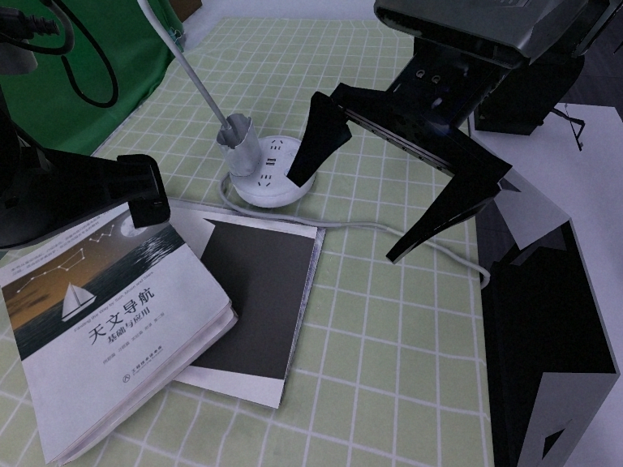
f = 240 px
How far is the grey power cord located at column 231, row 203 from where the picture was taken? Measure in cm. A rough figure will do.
About 36 cm
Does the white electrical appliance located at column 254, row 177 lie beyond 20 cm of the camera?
Yes
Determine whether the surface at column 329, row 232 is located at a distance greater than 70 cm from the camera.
No
